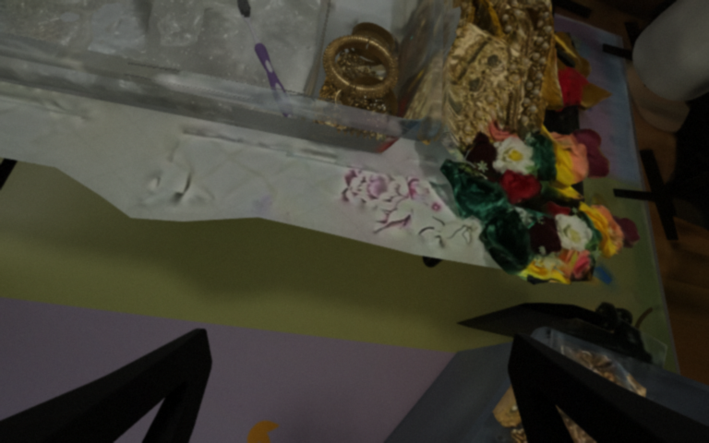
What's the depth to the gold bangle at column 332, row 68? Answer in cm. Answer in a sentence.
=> The camera is separated from the gold bangle at column 332, row 68 by 47 cm.
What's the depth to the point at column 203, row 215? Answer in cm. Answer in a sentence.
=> The camera is separated from the point at column 203, row 215 by 40 cm.
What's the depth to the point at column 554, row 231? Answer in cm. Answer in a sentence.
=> The camera is separated from the point at column 554, row 231 by 44 cm.
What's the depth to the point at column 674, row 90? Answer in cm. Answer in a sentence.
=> The camera is separated from the point at column 674, row 90 by 85 cm.
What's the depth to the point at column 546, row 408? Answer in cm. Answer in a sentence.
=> The camera is separated from the point at column 546, row 408 by 10 cm.
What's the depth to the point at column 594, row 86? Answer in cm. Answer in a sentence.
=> The camera is separated from the point at column 594, row 86 by 60 cm.
